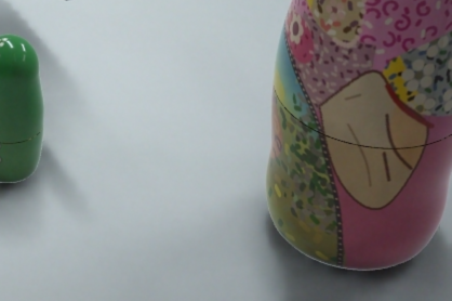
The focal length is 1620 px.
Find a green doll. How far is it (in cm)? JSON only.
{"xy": [3, 75], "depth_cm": 67.1}
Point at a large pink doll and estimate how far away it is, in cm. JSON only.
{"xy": [382, 192], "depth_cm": 63.0}
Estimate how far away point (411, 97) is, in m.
0.605
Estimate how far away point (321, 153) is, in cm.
62.8
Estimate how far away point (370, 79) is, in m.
0.603
